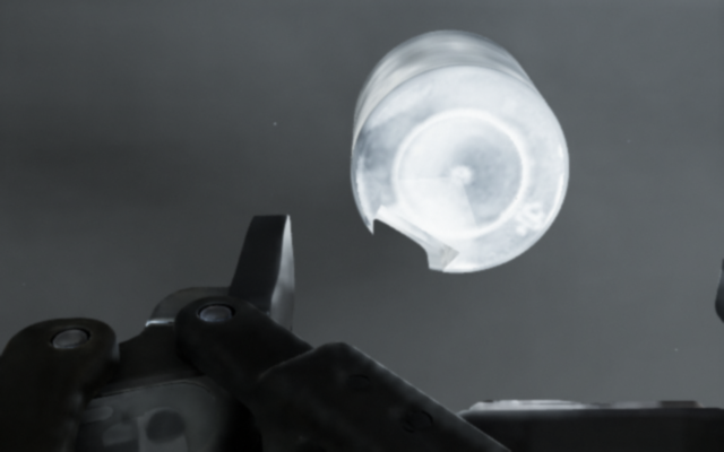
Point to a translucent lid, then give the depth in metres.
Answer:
(483,161), 0.211 metres

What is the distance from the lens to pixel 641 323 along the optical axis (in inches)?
11.30

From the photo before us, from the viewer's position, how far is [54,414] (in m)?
0.092

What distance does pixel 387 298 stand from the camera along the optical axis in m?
0.285

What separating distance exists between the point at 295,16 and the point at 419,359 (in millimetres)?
130

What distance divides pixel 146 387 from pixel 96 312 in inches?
7.59

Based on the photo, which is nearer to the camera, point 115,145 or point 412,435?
point 412,435

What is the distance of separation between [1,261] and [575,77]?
204mm

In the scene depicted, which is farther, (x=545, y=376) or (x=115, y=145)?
(x=545, y=376)

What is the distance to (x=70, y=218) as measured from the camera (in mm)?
274

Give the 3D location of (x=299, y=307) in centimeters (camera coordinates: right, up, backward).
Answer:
(-2.2, -2.9, -28.7)

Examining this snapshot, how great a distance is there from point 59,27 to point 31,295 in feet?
0.319

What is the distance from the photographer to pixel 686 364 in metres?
0.293

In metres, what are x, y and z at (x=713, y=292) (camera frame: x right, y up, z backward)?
(0.123, -0.023, -0.282)

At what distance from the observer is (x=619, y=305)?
0.933ft

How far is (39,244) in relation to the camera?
0.278 meters

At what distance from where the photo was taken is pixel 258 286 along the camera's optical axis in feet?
0.415

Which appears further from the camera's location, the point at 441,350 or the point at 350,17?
the point at 441,350
